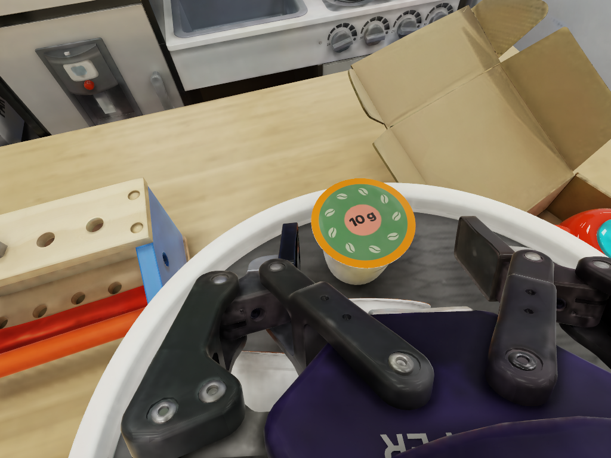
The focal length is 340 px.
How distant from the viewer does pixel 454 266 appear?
199 mm

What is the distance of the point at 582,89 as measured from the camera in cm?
33.8

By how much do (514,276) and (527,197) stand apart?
306 millimetres

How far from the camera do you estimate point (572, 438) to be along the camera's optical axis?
3.7 centimetres

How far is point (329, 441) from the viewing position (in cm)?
6.4

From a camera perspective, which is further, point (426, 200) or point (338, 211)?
point (426, 200)

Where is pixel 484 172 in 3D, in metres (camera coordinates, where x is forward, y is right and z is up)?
(0.347, 0.181, 0.057)

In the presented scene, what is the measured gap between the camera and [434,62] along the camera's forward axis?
0.356 m

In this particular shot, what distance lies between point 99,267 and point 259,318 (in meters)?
0.358

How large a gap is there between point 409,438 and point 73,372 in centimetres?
39.6

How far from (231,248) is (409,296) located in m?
0.105

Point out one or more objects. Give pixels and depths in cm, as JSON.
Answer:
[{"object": "white container", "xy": [372, 234], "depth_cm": 16.3}]

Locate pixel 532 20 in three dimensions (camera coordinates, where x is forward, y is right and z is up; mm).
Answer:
(348, 231, 212)

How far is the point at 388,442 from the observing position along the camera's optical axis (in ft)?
0.207

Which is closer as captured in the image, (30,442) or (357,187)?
(357,187)

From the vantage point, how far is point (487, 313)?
0.314 ft

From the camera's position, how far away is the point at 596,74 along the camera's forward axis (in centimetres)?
32.7

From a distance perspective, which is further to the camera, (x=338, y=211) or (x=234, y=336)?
(x=338, y=211)
